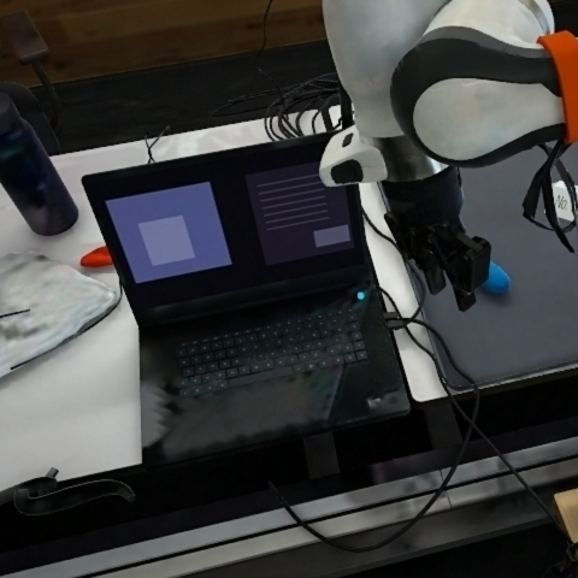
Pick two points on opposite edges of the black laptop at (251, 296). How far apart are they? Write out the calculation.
Real span ≈ 44.2 cm
Edges: (220, 150), (283, 443)
Apparent span = √((283 − 220)² + (443 − 150)²) = 300 px
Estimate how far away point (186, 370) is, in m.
1.07
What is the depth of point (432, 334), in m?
1.14
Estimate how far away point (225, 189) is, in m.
1.02
